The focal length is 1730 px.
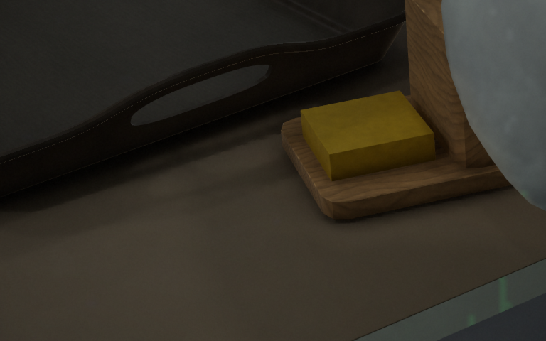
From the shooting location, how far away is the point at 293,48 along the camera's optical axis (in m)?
0.848

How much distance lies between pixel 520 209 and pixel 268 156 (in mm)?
134

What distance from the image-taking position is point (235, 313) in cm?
71.3

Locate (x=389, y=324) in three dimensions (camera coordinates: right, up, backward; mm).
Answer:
(47, -62, -695)

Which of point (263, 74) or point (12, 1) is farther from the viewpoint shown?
point (12, 1)

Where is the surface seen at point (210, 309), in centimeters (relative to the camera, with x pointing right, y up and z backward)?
(-2.6, -5.8, -71.8)

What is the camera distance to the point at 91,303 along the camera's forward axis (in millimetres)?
731

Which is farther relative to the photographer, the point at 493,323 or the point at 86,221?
the point at 493,323

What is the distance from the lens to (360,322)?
0.698 m

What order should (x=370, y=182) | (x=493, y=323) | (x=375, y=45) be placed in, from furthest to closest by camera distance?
(x=493, y=323)
(x=375, y=45)
(x=370, y=182)

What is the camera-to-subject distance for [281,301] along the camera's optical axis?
0.718 metres

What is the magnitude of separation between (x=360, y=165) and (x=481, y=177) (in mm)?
55

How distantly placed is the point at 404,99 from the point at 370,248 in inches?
3.96

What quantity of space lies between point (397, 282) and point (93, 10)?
1.175ft

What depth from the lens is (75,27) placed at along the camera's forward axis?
3.252ft

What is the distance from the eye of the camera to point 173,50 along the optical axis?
0.949 metres

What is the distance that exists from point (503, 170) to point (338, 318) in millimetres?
281

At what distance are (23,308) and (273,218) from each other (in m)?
0.122

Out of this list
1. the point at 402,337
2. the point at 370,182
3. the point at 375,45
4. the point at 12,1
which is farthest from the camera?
the point at 12,1

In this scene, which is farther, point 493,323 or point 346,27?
point 493,323

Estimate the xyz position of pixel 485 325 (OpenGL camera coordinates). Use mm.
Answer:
(284, -207, -2303)

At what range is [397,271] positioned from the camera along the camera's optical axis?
73.0 cm

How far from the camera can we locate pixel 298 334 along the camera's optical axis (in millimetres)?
695
